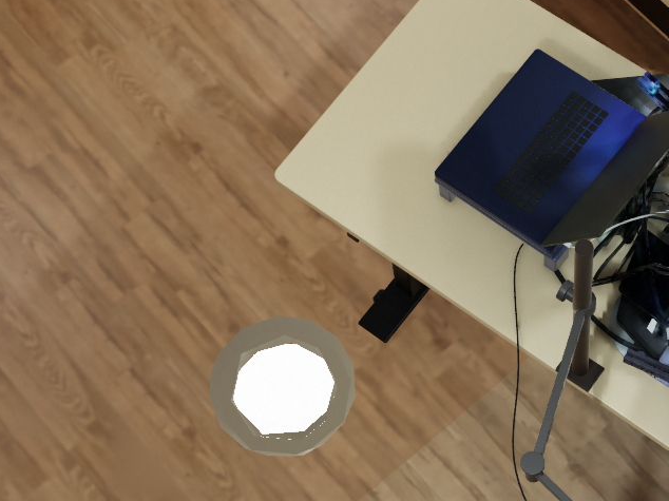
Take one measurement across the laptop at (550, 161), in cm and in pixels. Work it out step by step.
True span ~ 37.1 cm
Edges: (501, 223), (608, 91)
Span in pixels = sqrt((608 - 501)**2 + (223 - 91)**2) = 170 px
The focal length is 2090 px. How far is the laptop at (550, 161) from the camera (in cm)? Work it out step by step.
Distance from the camera = focal length * true span / span in pixels = 2090 * 37.1 / 170 = 456.1 cm
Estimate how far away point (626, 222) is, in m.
4.261
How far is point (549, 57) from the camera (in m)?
4.440
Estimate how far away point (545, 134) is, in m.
4.358
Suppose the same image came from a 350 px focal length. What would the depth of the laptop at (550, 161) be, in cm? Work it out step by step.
Distance from the camera = focal length * true span / span in pixels = 350 * 37.1 / 170 = 76.4 cm
